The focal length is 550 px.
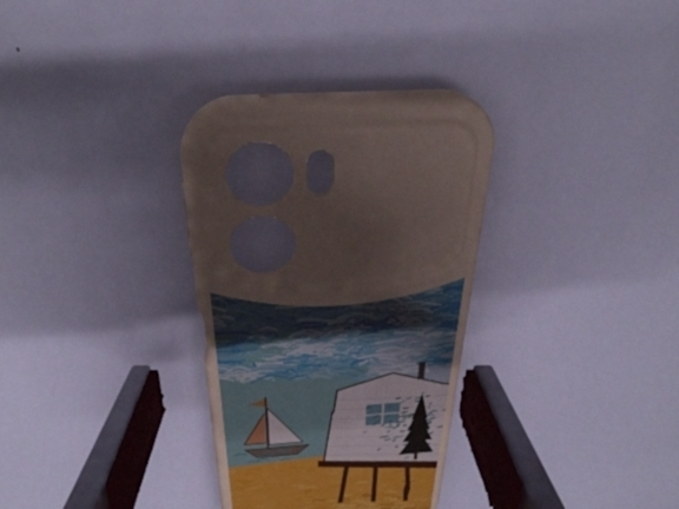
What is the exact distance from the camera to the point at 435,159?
0.468ft

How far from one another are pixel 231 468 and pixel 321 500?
0.120 feet

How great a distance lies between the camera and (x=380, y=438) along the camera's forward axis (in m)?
0.188

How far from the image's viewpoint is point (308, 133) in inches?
5.28

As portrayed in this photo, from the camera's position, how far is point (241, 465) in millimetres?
184

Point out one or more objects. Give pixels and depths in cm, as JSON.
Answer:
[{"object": "phone case", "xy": [305, 429], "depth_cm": 18.1}]

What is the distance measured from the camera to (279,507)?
0.644ft

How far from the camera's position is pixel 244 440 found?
17.9 centimetres

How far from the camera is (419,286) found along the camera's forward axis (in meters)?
0.161

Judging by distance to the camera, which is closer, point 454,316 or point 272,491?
point 454,316

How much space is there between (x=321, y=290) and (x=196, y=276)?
0.035 meters

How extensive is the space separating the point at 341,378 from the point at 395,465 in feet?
0.151

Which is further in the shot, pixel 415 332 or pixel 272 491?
pixel 272 491

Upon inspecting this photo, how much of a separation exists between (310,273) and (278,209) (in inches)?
0.85

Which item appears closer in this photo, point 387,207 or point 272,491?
point 387,207

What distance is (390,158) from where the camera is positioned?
0.461ft

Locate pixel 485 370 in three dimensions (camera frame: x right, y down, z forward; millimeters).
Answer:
(41, 32, 157)

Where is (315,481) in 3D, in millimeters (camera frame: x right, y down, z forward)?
(-8, 79, 193)
